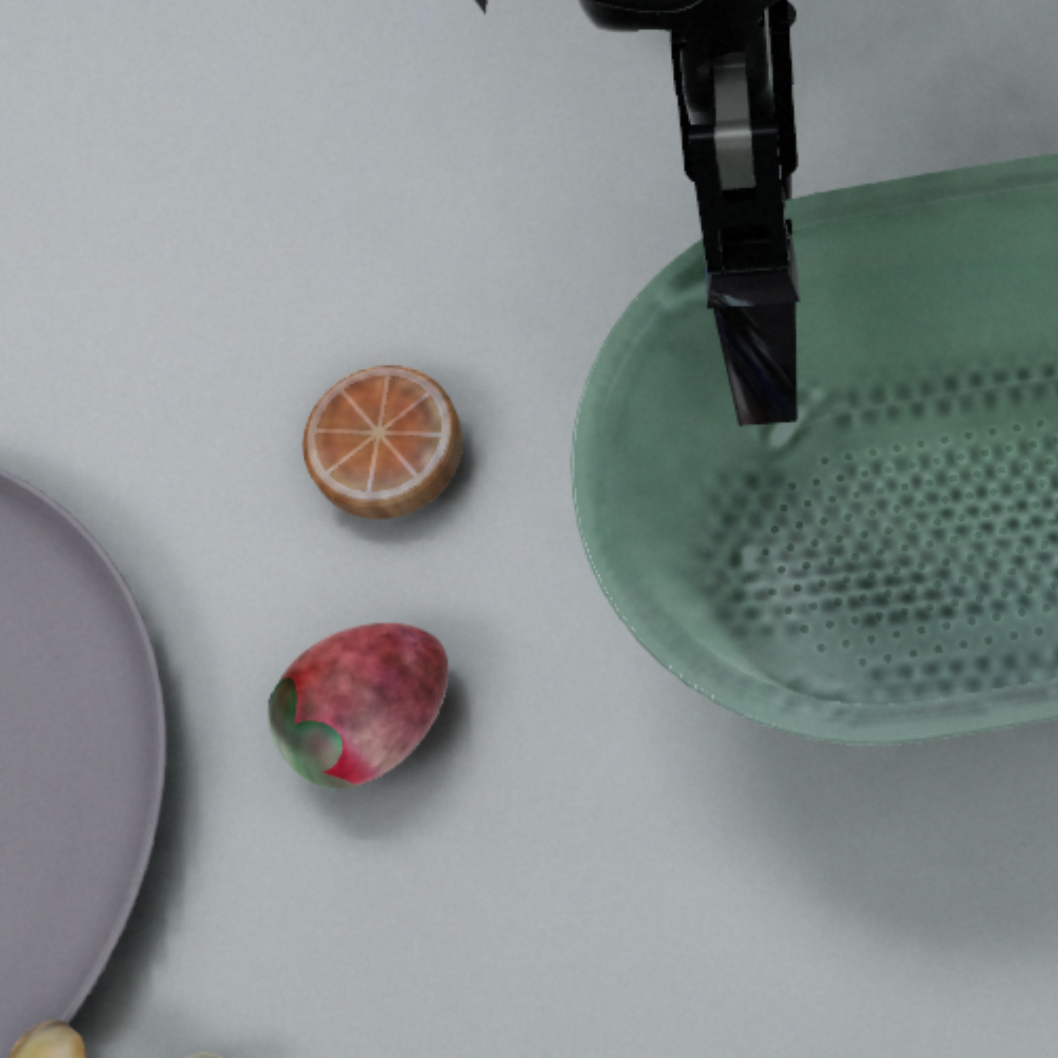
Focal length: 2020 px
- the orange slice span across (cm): 6
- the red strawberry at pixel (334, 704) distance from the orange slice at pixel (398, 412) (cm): 12
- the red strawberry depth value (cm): 65
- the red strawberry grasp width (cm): 6
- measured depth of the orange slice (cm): 73
